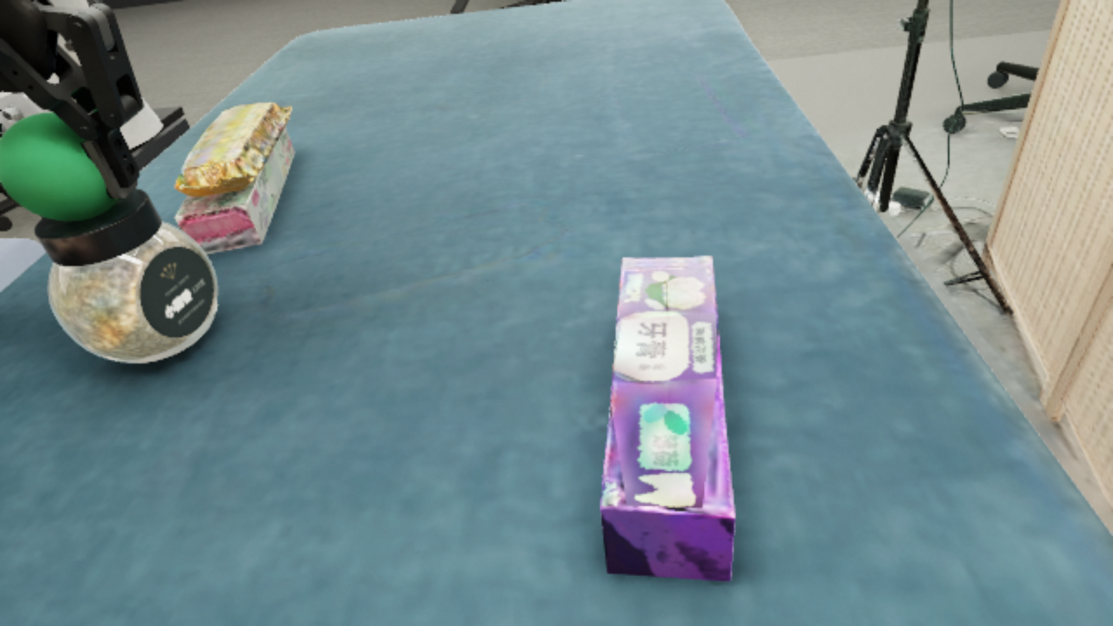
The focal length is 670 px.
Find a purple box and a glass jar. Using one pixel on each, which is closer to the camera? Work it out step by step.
Purple box: at (658, 376), depth ≈ 32.7 cm
Glass jar: at (106, 299), depth ≈ 40.9 cm
Compare the depths: 32.7 < 40.9
Closer to the camera: purple box
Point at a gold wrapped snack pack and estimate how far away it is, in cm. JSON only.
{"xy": [225, 153], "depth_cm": 57.2}
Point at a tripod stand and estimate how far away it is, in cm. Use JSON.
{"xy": [891, 152], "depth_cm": 132.7}
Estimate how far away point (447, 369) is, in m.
0.419
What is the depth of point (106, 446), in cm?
39.9
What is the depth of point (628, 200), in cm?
56.2
